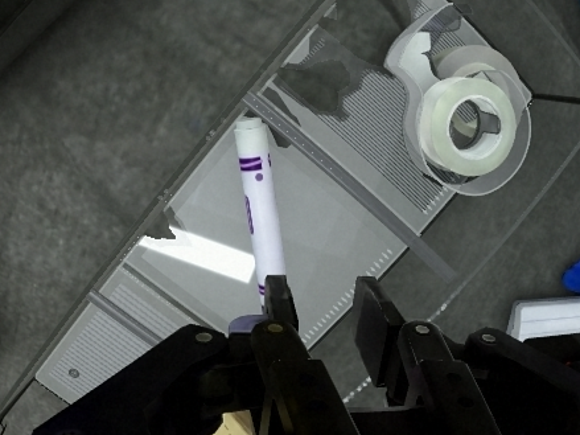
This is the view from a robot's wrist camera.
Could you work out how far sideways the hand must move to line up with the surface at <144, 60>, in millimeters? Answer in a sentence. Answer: Compared with the fingertips, the surface at <144, 60> sits off to the side by 75 mm left.
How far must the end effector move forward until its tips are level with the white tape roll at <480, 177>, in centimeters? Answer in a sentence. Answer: Measured along the approach axis, the fingertips are short of the white tape roll at <480, 177> by 6.0 cm.
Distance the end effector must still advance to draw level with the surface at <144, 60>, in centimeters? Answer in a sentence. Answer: Only counting the approach direction, the surface at <144, 60> is forward of the fingertip plane by 8.7 cm.
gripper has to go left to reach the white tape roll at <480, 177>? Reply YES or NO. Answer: NO.
